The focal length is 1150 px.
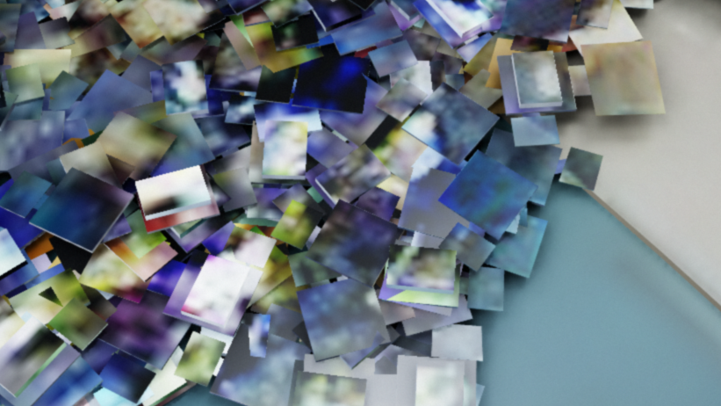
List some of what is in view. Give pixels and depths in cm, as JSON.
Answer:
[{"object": "loose component", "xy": [528, 89], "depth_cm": 19.5}]

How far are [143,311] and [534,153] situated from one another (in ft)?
0.231

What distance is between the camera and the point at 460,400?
0.571 ft

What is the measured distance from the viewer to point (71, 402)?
6.82 inches

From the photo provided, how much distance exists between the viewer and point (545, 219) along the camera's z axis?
0.193m

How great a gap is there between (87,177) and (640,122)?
95mm

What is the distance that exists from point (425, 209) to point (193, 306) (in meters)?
0.040

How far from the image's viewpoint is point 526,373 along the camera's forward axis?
18.0 centimetres

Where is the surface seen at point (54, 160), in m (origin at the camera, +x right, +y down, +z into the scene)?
(-0.051, -0.007, 0.193)

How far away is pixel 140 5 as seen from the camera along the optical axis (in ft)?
0.690

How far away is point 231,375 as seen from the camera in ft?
0.581

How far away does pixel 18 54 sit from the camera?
0.206 meters

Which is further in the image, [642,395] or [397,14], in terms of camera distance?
[397,14]

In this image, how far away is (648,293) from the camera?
18.6 centimetres

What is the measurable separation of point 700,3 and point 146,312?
0.116 metres

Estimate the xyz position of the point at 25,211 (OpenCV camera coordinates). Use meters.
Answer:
(-0.054, 0.001, 0.186)

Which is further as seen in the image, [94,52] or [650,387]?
[94,52]
